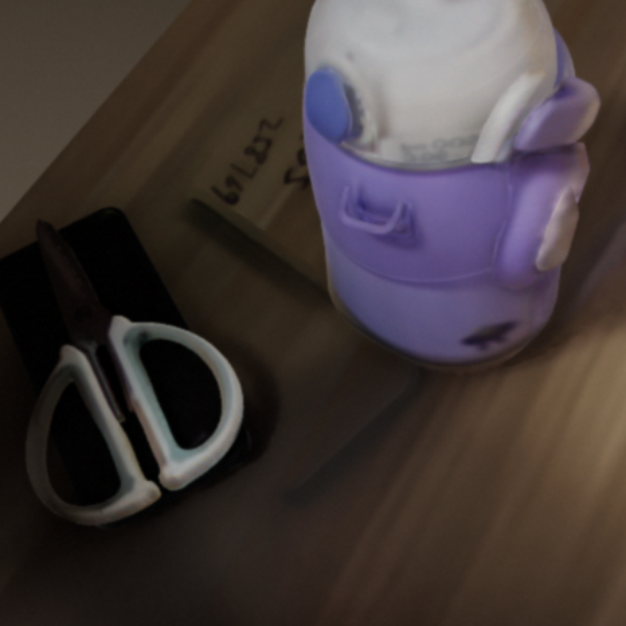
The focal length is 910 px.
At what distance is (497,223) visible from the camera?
30.0 centimetres

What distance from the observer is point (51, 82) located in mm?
1741

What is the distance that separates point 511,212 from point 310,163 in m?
0.07

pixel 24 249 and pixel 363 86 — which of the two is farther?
pixel 24 249

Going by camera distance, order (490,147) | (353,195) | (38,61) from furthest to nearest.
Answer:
1. (38,61)
2. (353,195)
3. (490,147)

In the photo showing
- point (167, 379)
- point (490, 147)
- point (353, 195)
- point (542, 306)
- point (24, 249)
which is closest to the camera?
point (490, 147)

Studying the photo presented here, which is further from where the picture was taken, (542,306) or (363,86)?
(542,306)

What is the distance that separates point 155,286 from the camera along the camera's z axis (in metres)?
0.42

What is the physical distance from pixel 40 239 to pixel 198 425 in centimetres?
13.5

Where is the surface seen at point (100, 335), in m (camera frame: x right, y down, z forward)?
(-0.095, 0.010, 0.406)

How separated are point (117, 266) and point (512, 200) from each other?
21.2 centimetres

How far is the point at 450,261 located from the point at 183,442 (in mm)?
140

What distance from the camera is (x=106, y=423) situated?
14.85 inches

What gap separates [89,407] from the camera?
38.4 centimetres

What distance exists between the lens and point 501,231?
11.93 inches

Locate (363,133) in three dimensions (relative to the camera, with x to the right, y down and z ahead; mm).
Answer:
(16, -57, 288)

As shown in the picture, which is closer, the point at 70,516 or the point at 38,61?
the point at 70,516

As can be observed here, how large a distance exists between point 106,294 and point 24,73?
1.49 metres

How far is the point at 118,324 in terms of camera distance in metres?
0.40

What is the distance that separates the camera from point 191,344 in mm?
389

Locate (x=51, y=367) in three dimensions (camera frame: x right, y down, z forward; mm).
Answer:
(-118, 25, 412)

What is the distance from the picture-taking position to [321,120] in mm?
285

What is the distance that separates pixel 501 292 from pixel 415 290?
1.23 inches
